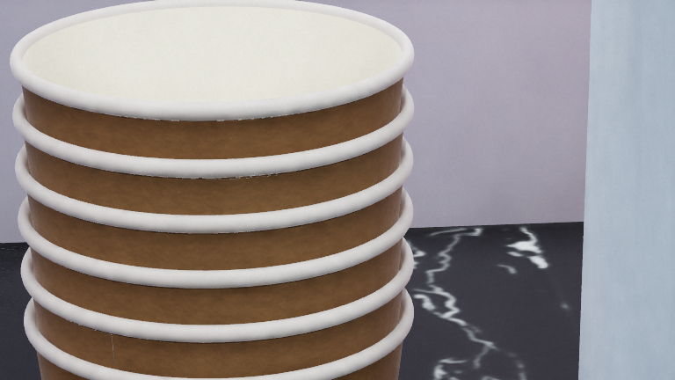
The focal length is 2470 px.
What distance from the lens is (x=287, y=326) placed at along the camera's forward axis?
1.689ft

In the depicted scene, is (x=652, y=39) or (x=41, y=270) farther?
(x=41, y=270)

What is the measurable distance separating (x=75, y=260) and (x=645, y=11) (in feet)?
0.628

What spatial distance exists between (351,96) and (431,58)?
0.354 m

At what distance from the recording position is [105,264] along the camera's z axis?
0.514 metres

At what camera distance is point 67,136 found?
51.4cm

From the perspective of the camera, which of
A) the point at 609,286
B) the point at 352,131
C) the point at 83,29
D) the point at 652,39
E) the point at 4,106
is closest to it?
the point at 652,39

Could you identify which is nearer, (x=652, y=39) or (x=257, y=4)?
(x=652, y=39)

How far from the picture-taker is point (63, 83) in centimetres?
55.9

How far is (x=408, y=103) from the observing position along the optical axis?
538 mm

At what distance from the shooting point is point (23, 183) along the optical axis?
52.9cm

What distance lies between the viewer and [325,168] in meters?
0.511

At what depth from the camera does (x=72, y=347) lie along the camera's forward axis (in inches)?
20.85

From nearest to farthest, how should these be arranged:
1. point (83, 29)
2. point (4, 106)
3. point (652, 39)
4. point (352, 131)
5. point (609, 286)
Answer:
point (652, 39) → point (609, 286) → point (352, 131) → point (83, 29) → point (4, 106)

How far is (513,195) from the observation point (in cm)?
87.9

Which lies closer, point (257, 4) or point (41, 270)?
point (41, 270)

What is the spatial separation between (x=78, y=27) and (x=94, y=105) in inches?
2.54

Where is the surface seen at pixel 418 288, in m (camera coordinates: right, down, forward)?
(0.027, 0.033, 0.822)

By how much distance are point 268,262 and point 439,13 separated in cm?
35.4

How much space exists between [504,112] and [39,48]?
1.125 feet

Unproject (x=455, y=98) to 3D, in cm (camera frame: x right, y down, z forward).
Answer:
(4.1, -3.2, 86.5)

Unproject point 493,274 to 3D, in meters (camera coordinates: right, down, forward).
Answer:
(0.053, 0.029, 0.834)

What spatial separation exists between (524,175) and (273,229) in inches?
14.80
